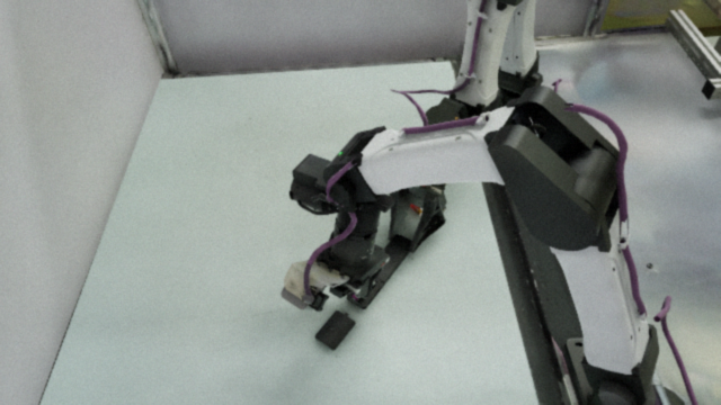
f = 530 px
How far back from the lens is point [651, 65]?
122.6 centimetres

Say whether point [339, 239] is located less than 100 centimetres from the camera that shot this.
yes

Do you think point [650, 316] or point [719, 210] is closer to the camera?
point [650, 316]

